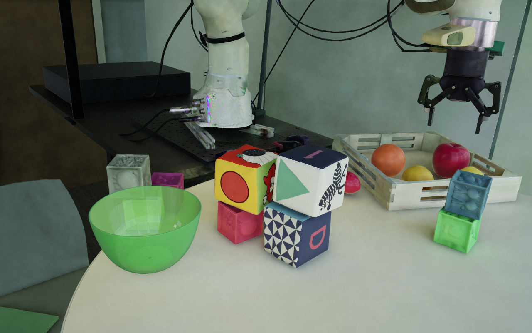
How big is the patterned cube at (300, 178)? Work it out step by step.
Real size ~ 10.3 cm
Edges: (274, 175), (344, 185)
Size in pixels = sqrt((344 - 274)**2 + (185 - 175)**2) = 71 px
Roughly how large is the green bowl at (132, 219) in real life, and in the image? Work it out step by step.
Real size ~ 13.3 cm
Edges: (92, 229), (196, 229)
Size in pixels = 196 - 92 = 104 px
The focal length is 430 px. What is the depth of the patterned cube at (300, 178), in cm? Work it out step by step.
Distance from the camera = focal length * real size / size in pixels = 430 * 10.3 / 71 = 62.4 cm
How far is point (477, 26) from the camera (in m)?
0.79
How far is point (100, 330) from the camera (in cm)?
50.4
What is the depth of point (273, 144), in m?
1.21
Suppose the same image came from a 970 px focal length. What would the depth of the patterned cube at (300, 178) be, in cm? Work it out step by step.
Distance from the camera = focal length * real size / size in pixels = 970 * 10.3 / 71 = 140.7 cm
